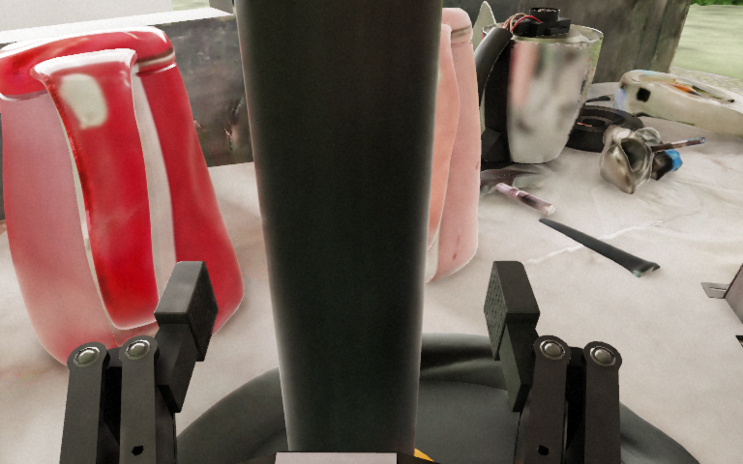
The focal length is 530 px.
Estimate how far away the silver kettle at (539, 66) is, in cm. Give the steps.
True size ~ 21.2 cm
Endpoints: (536, 7), (544, 163)
Size in the image = sqrt((544 - 536)**2 + (163 - 7)**2) = 156 px
Depth = focal length * true size / size in the image = 530 * 21.2 / 156 = 72.0 cm
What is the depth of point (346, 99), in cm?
10.3
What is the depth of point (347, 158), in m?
0.11
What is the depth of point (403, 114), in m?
0.11
